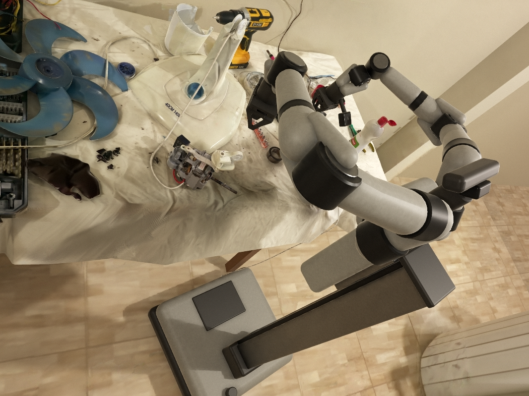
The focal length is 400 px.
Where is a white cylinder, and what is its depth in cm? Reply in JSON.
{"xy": [192, 36], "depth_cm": 116.2}
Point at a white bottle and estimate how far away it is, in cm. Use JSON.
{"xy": [360, 139], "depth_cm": 131.2}
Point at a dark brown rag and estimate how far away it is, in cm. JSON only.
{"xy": [62, 168], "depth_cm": 86.3}
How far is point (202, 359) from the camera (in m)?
1.56
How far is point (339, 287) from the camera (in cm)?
104.7
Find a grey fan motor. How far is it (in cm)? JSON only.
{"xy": [203, 160], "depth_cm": 98.5}
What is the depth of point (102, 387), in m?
1.50
